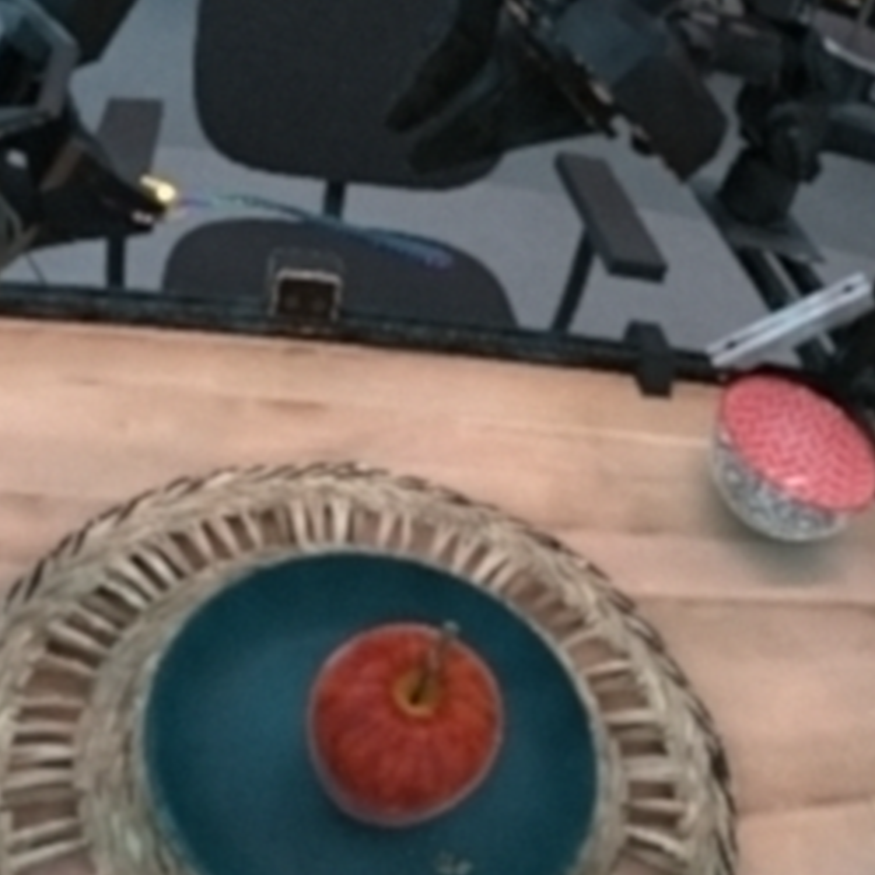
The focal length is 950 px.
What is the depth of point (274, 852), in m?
0.370
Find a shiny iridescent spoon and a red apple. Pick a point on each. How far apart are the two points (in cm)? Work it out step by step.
Shiny iridescent spoon: at (337, 225), depth ≈ 39.4 cm
Red apple: at (390, 757), depth ≈ 32.7 cm
Offset across the image ≈ 20.8 cm
Depth offset = 39.4 - 32.7 = 6.7 cm
Total distance = √(offset across the image² + depth offset²) = √(20.8² + 6.7²) = 21.9 cm
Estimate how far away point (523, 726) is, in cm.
42.8
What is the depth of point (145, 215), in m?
0.361
